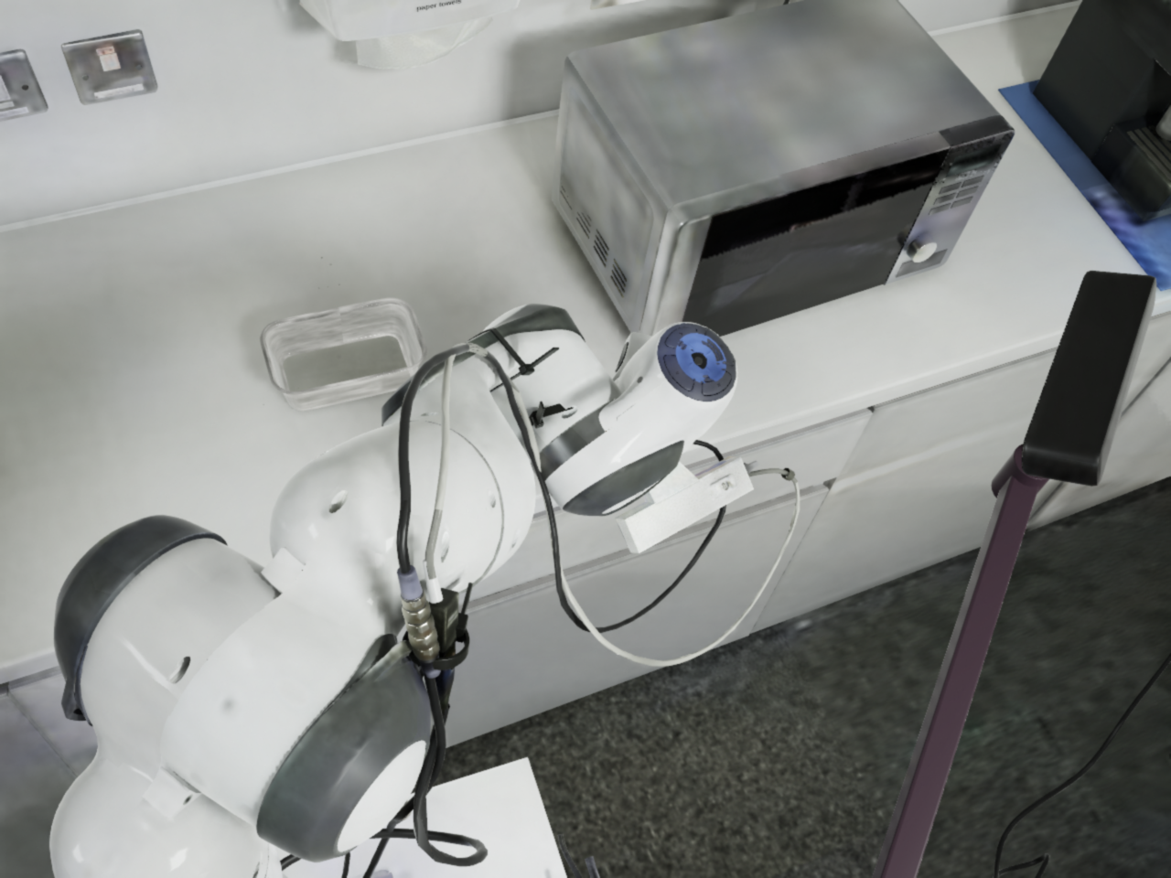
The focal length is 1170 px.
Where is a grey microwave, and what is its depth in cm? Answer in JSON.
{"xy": [743, 178], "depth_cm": 125.2}
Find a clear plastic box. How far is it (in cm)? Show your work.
Pixel: (388, 331)
Edges: (268, 370), (422, 336)
Apparent span = sqrt((422 - 268)^2 + (370 - 336)^2) = 158 px
Real span: about 17.7 cm
Depth = focal length * real span / apparent span = 1170 * 17.7 / 158 = 131.1 cm
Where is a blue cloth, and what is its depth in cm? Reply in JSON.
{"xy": [1145, 247], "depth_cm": 162.7}
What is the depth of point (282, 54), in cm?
139.3
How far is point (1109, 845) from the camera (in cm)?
208.2
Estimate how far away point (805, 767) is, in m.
2.101
